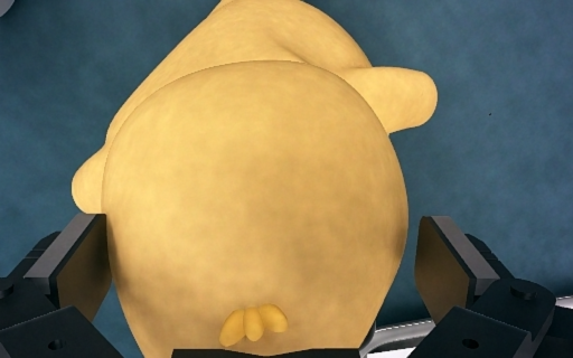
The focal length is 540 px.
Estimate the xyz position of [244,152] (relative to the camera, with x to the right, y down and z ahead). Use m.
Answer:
(-0.009, -0.006, 0.119)

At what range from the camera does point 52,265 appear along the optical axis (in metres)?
0.114

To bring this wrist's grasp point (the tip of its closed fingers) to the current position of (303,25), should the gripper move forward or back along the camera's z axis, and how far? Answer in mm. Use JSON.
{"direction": "forward", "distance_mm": 59}

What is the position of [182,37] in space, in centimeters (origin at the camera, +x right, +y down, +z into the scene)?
(-5.6, -7.6, 29.2)

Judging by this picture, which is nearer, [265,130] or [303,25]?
[265,130]

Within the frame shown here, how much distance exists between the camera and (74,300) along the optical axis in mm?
120

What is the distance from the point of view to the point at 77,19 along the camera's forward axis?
0.286 metres

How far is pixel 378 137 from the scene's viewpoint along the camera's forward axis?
143 millimetres

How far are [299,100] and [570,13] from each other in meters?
0.239

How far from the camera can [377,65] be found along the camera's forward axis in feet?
0.990

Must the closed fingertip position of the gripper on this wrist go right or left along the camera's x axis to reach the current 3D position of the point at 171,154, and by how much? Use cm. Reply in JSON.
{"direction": "left", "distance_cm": 2.1}

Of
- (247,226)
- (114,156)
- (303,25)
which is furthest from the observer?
(303,25)

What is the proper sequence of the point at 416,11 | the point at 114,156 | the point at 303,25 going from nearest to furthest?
the point at 114,156 → the point at 303,25 → the point at 416,11

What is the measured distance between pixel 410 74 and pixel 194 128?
124 mm

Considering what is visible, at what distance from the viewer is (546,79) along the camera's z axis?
1.013 ft

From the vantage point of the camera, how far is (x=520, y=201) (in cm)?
33.4

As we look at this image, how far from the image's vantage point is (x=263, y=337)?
0.398 feet

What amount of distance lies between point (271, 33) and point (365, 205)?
0.326ft

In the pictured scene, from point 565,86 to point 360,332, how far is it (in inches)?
9.64

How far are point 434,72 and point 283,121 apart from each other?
206mm

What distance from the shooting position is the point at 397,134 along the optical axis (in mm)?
316

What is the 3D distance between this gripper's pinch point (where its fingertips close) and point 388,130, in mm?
87

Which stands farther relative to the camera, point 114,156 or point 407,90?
point 407,90

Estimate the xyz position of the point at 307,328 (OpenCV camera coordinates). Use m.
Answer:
(0.005, 0.034, 0.122)

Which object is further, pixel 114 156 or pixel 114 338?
pixel 114 338

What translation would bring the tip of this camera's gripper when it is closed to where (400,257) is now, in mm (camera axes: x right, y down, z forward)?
(39, 6, 1)

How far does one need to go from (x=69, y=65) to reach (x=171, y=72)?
4.80 inches
